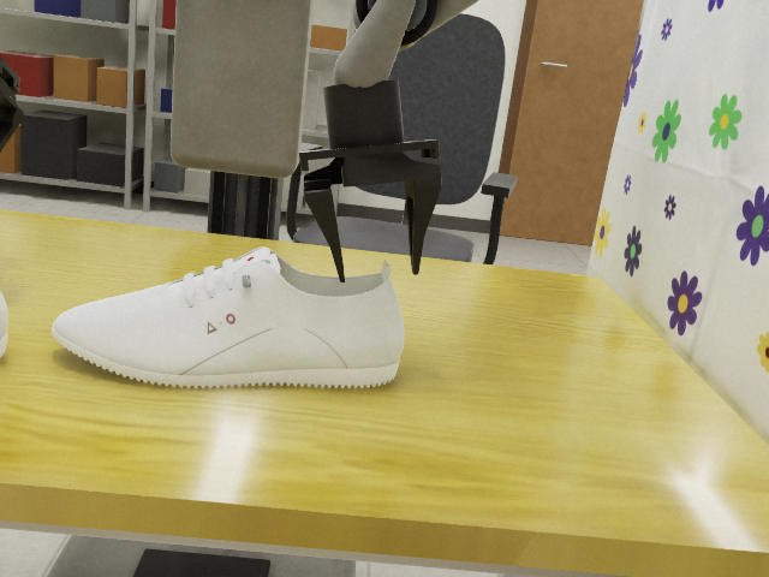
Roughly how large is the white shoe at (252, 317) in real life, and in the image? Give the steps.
Actual span: about 25.8 cm
Opposite edges: (56, 317), (402, 317)
Span in the image = 402 - 56 = 346 px
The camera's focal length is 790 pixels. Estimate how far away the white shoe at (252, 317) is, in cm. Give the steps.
Depth = focal length * actual span / span in the image = 790 * 25.8 / 346 = 58.9 cm
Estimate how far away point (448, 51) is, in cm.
231.9
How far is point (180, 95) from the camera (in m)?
1.022
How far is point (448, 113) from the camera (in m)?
2.338
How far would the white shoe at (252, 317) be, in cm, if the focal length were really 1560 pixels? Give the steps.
Depth = focal length * actual span / span in the image = 1560 * 25.8 / 346 = 116.3 cm
